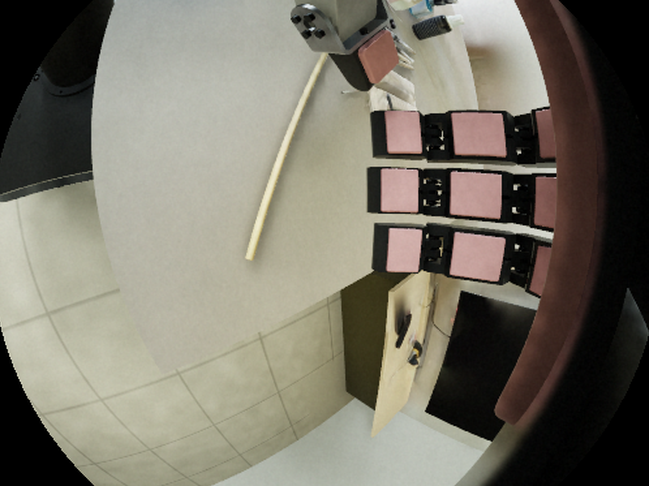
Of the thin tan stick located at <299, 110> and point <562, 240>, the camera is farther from the thin tan stick located at <299, 110>.
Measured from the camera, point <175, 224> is 11.9 cm away.
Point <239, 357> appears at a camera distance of 98.4 cm.
